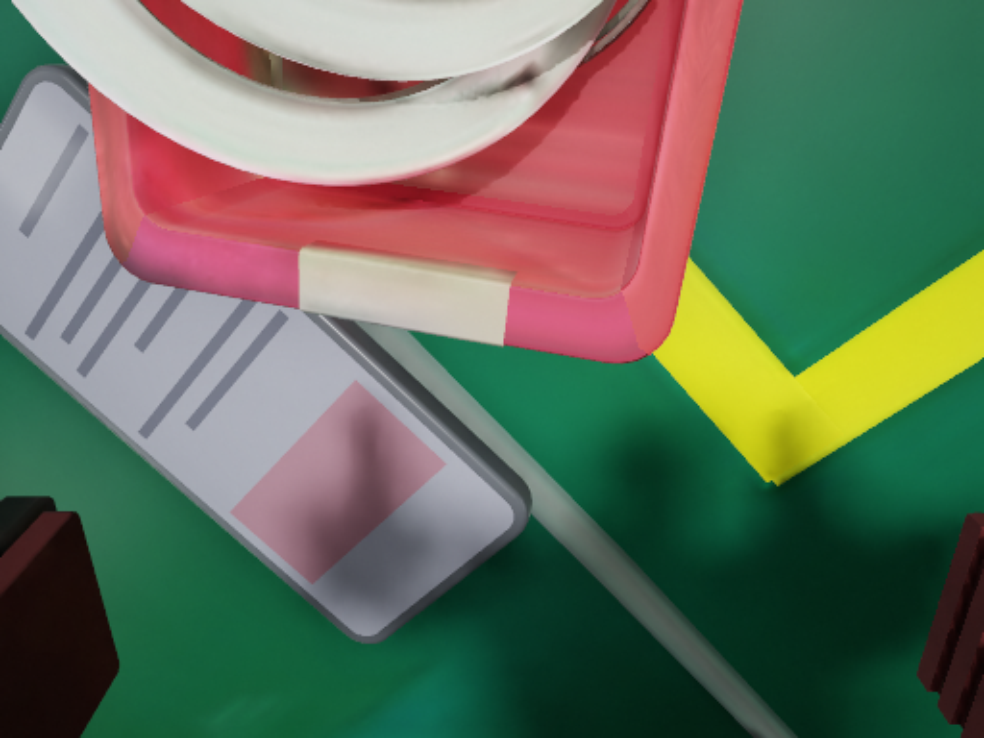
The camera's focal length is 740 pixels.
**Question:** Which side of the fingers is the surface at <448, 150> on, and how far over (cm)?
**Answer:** 1.0 centimetres to the left

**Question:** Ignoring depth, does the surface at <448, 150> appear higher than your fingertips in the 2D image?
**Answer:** Yes

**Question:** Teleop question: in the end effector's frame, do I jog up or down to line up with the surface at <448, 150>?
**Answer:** Up

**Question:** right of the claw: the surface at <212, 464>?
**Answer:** No

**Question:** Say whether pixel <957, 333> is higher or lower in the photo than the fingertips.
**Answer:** Higher

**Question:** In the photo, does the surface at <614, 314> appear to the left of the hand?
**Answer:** No

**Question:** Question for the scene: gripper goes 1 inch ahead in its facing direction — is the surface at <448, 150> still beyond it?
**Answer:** Yes

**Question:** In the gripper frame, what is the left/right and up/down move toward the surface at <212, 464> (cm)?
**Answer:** 7.7 centimetres to the left, 5.0 centimetres down

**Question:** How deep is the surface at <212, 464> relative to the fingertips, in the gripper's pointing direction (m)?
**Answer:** 0.093 metres

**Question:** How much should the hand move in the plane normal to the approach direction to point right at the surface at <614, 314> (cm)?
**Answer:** 1.6 centimetres to the right, 1.4 centimetres up

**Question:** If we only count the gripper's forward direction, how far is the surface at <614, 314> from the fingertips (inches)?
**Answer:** 1.2 inches

